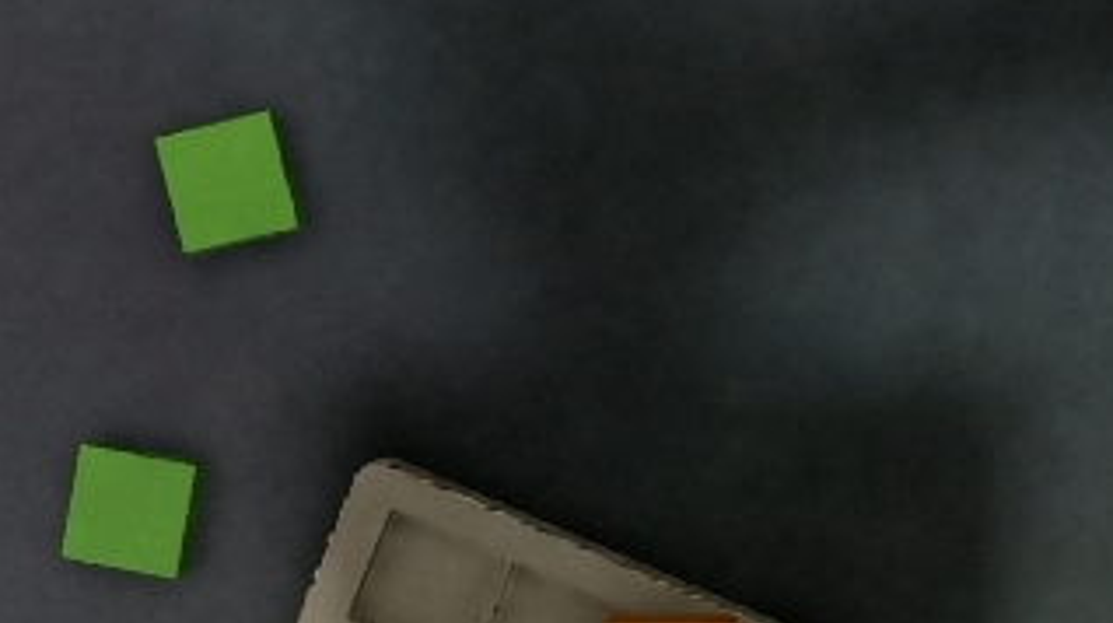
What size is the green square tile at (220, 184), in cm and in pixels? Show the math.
Real size ≈ 2.7 cm
Endpoints: (171, 197), (290, 168)
Size in the image = sqrt((290 - 171)^2 + (197 - 168)^2) = 122 px
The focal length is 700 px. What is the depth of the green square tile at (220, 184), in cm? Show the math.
Distance = focal length * real size / size in the image = 700 * 2.7 / 122 = 15.5 cm
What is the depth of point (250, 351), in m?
0.160
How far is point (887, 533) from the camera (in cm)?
16.1
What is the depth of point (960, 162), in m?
0.158
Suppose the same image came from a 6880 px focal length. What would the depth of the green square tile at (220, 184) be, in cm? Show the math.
Distance = focal length * real size / size in the image = 6880 * 2.7 / 122 = 152.3 cm
